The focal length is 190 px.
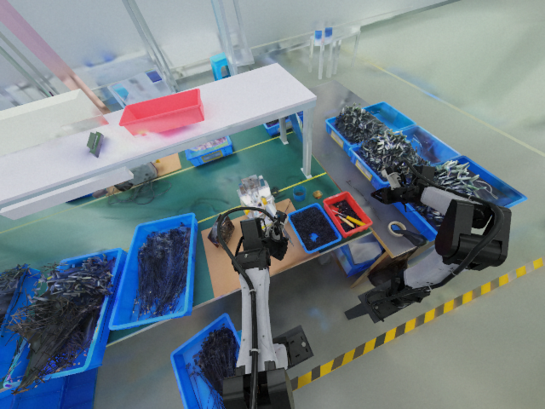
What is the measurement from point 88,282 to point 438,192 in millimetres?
1233

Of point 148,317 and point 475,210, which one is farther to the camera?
point 148,317

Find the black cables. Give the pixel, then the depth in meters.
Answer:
[161, 244], 0.897 meters

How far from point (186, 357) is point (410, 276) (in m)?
1.009

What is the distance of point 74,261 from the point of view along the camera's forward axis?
87.0 cm

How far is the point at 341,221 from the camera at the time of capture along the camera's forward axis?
89.3 cm

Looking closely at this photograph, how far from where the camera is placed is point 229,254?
16.92 inches

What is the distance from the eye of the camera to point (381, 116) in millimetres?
1290

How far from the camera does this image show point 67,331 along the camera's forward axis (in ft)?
2.254

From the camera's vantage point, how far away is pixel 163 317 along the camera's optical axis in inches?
27.07

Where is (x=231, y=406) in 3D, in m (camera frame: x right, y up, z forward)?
(-0.057, -0.280, 0.269)

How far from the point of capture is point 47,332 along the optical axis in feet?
2.199

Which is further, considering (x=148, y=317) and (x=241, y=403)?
(x=148, y=317)

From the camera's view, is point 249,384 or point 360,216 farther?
point 360,216

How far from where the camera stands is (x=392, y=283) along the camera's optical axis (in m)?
0.638

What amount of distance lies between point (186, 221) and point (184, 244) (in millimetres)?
126

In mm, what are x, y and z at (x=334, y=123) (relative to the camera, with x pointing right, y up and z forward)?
(389, 513, 1217)

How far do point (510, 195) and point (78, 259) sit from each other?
1889mm
